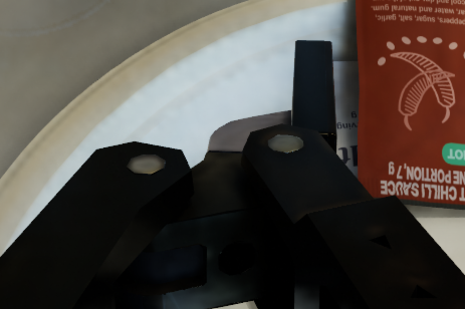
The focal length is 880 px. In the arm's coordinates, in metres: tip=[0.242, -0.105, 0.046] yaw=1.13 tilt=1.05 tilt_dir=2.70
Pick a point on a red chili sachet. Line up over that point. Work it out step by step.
Red chili sachet: pixel (442, 21)
Spot straight below the gripper: (427, 206)
Error right in the image ~ 0.004 m
Error up in the image ~ 0.043 m
Image right, in the arm's axes = (cos(yaw), sin(yaw)) = (cos(1.13), sin(1.13)) = (0.427, 0.904)
Image up, in the arm's axes = (-sin(yaw), cos(yaw)) = (-0.904, 0.427)
Move = error right * image right + error up * image up = 0.004 * (0.427, 0.904) + 0.043 * (-0.904, 0.427) = (-0.037, 0.022) m
New position = tip + move = (0.242, -0.105) + (-0.037, 0.022) = (0.205, -0.083) m
Distance to move = sqrt((-0.037)**2 + 0.022**2) = 0.043 m
Lined up already (within 0.02 m)? 0.043 >= 0.02, so no
